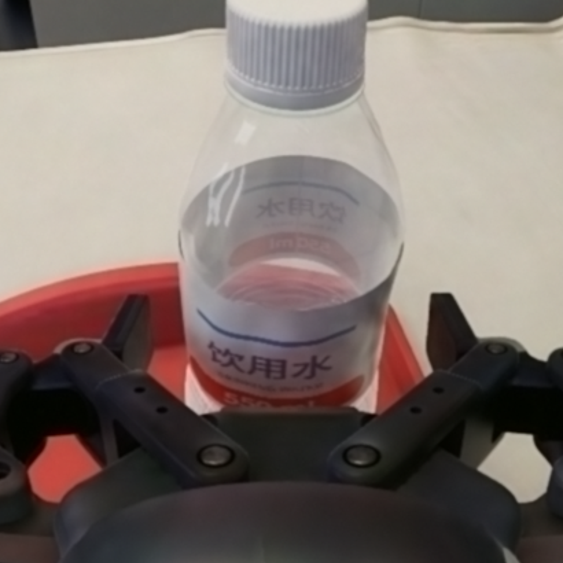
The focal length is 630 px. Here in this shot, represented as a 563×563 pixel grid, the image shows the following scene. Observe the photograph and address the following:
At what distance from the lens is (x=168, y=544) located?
69mm

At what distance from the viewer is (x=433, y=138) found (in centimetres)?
46.8

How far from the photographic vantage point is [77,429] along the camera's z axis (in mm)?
153

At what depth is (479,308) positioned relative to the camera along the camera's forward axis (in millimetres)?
359

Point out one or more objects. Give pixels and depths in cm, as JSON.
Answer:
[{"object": "clear plastic bottle", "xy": [313, 282], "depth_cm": 14.5}]

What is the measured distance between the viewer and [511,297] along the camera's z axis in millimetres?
364

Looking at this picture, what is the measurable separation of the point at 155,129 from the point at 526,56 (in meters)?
0.368

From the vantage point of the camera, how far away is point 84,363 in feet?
0.478

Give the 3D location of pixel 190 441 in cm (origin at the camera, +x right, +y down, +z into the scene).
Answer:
(-1.7, 3.0, 11.4)

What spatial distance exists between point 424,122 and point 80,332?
31.2 centimetres

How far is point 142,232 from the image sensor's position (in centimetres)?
39.4

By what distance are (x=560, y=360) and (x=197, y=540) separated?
0.107m

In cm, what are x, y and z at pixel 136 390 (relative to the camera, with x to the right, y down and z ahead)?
(-3.0, 2.4, 13.1)

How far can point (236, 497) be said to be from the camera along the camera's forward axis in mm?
74
